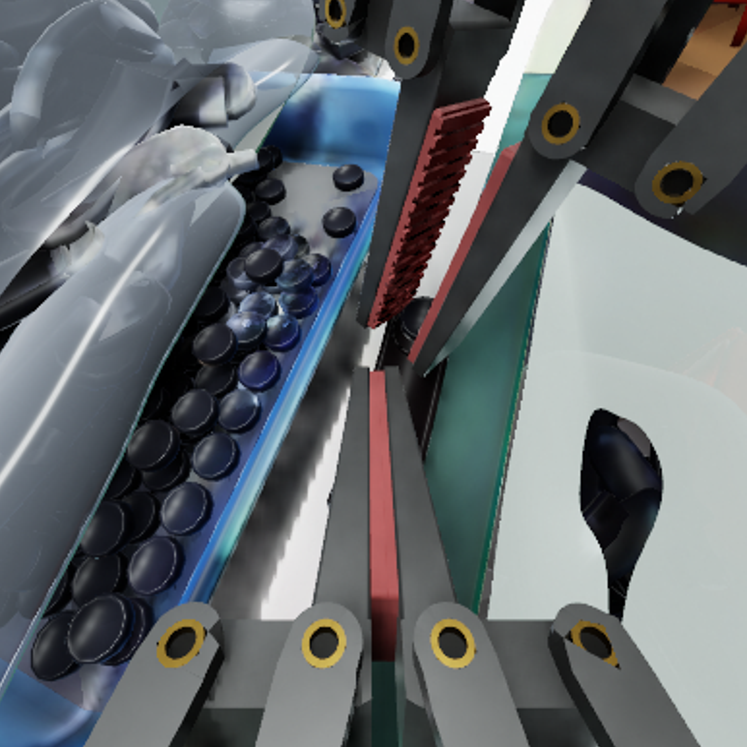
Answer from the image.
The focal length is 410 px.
1. Estimate the distance from the camera to the spot at (134, 184).
The spot at (134, 184) appears at a camera distance of 14.5 cm.
2. If I want the fingers aimed exactly at the spot at (239, 415), how do I shift them without going forward?
Centering the claw on the spot at (239, 415) means moving it 4.9 cm to the left and 1.4 cm down.
3. What horizontal-and-vertical displacement aligns the gripper with the spot at (180, 111)?
The planar move that aligns the end effector with the spot at (180, 111) is 8.0 cm to the left and 8.4 cm up.
4. So how far away from us is the spot at (239, 415) in this picture?
The depth of the spot at (239, 415) is 14.8 cm.
5. What planar nudge makes the fingers point straight at the spot at (134, 184)?
For the TCP to aim directly at the spot at (134, 184), the required in-plane correction is 8.5 cm to the left and 6.0 cm up.
